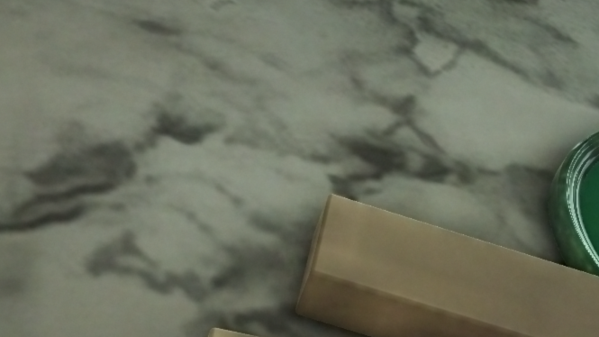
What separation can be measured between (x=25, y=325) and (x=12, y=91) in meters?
0.070

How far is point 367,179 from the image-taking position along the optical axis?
0.266 metres

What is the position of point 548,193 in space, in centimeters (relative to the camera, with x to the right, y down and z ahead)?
(6.6, 0.7, 28.0)

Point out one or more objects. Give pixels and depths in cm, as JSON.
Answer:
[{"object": "wooden block", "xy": [569, 318], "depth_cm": 22.7}]

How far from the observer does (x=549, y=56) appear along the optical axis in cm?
32.7

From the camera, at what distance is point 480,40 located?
1.062ft

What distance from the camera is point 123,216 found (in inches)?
9.37

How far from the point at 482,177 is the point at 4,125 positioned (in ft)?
0.400

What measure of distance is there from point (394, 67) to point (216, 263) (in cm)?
9.6

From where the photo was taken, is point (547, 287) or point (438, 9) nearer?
point (547, 287)

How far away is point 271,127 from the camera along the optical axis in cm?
27.2

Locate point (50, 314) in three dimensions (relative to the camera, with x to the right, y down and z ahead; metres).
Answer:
(-0.050, 0.030, 0.215)

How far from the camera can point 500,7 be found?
34.0 cm

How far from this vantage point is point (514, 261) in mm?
236

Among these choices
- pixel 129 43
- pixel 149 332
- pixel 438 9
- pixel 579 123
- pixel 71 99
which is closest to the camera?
pixel 149 332

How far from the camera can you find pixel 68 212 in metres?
0.235

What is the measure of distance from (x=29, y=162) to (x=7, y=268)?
0.032 meters

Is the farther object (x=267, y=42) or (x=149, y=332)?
(x=267, y=42)
